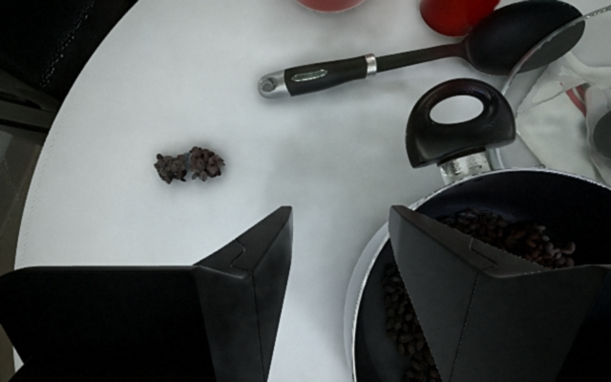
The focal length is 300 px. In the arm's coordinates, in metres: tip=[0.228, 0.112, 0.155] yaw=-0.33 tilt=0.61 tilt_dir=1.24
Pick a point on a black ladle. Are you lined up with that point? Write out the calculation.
Black ladle: at (504, 35)
Spot straight below the gripper: (323, 239)
Error right in the image ≈ 0.207 m
Error up in the image ≈ 0.225 m
Image right, in the arm's axes = (cos(yaw), sin(yaw)) = (cos(-0.33), sin(-0.33)) = (0.946, -0.324)
Image up, in the arm's axes = (-sin(yaw), cos(yaw)) = (0.324, 0.946)
Move = error right × image right + error up × image up = 0.207 × (0.946, -0.324) + 0.225 × (0.324, 0.946) = (0.269, 0.146) m
Target = tip + move = (0.228, 0.112) + (0.269, 0.146) = (0.497, 0.258) m
Length of the move = √(0.269² + 0.146²) = 0.306 m
Lined up (within 0.02 m)? 0.306 ≥ 0.02, so no
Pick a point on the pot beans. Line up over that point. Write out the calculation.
Pot beans: at (410, 351)
Spot straight below the gripper: (323, 239)
Error right in the image ≈ 0.077 m
Error up in the image ≈ -0.102 m
Image right, in the arm's axes = (cos(yaw), sin(yaw)) = (cos(-0.33), sin(-0.33)) = (0.946, -0.324)
Image up, in the arm's axes = (-sin(yaw), cos(yaw)) = (0.324, 0.946)
Move = error right × image right + error up × image up = 0.077 × (0.946, -0.324) + (-0.102) × (0.324, 0.946) = (0.040, -0.121) m
Target = tip + move = (0.228, 0.112) + (0.040, -0.121) = (0.268, -0.009) m
Length of the move = √(0.040² + (-0.121)²) = 0.127 m
Lined up already (within 0.02 m)? 0.127 ≥ 0.02, so no
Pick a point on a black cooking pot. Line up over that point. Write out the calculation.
Black cooking pot: at (577, 219)
Spot straight below the gripper: (323, 239)
Error right in the image ≈ 0.212 m
Error up in the image ≈ 0.014 m
Image right, in the arm's axes = (cos(yaw), sin(yaw)) = (cos(-0.33), sin(-0.33)) = (0.946, -0.324)
Image up, in the arm's axes = (-sin(yaw), cos(yaw)) = (0.324, 0.946)
Move = error right × image right + error up × image up = 0.212 × (0.946, -0.324) + 0.014 × (0.324, 0.946) = (0.205, -0.055) m
Target = tip + move = (0.228, 0.112) + (0.205, -0.055) = (0.433, 0.057) m
Length of the move = √(0.205² + (-0.055)²) = 0.212 m
Lined up already (within 0.02 m)? 0.212 ≥ 0.02, so no
